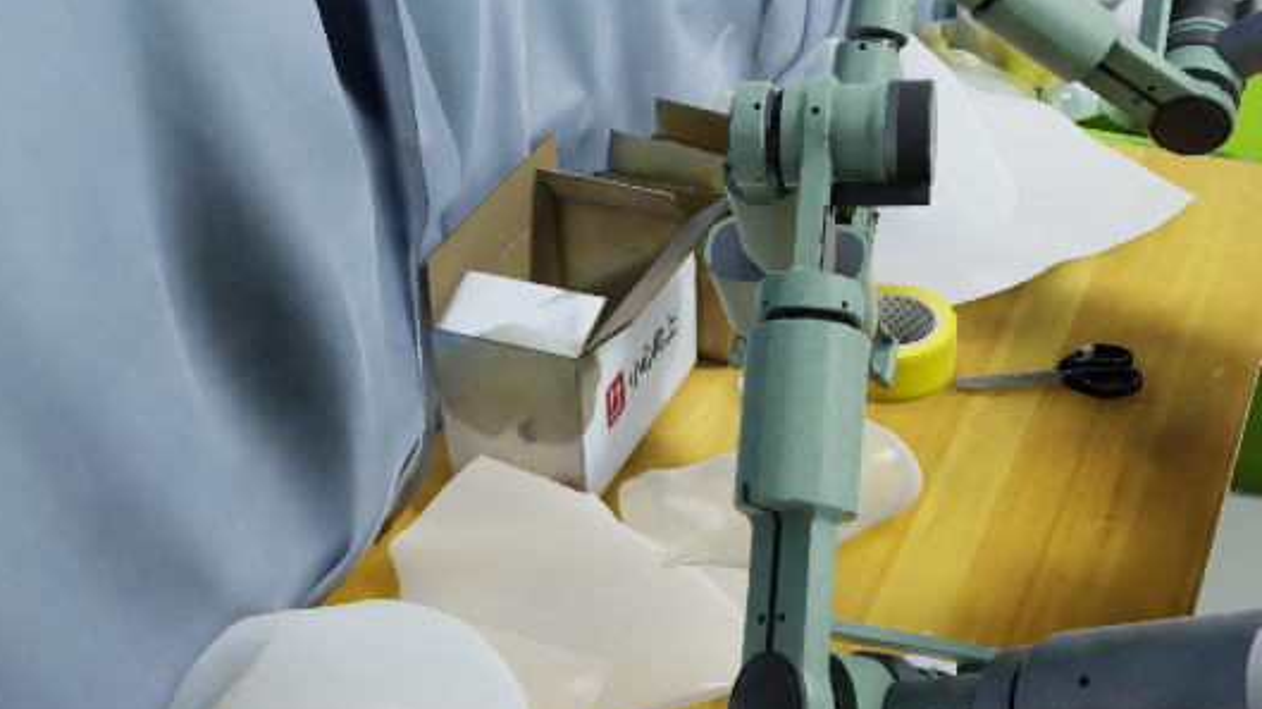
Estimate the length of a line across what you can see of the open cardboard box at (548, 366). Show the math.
Real size ≈ 25.1 cm
Opposite edges: (526, 470), (589, 176)
Size in the image = sqrt((589 - 526)^2 + (470 - 176)^2) = 301 px
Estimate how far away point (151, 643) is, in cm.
108.4
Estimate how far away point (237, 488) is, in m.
1.129
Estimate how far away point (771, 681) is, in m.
0.836
